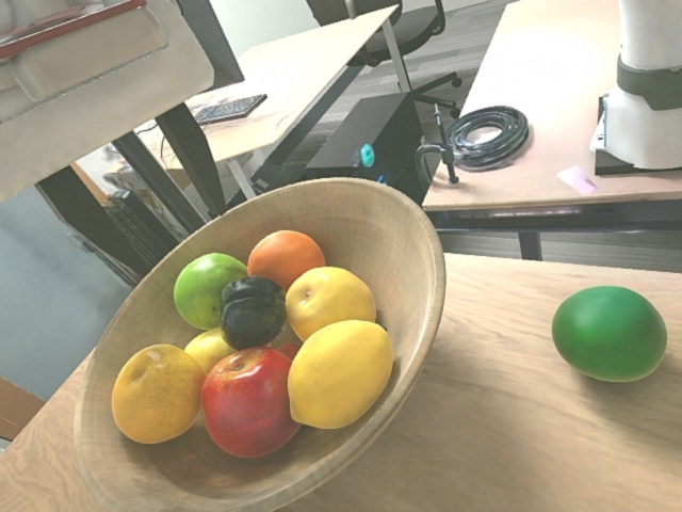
Depth reading at the golden-yellow fruit at (156, 401) in inches?
11.8 inches.
The yellow lemon at (333, 356) further away than the keyboard at (240, 108)?
No.
Tell me the distance from the viewpoint to the red apple at (254, 397). (in inches)
11.7 inches.
How far does the dark round fruit at (257, 316) lie from the point of view of this shot in inches?
13.0 inches.
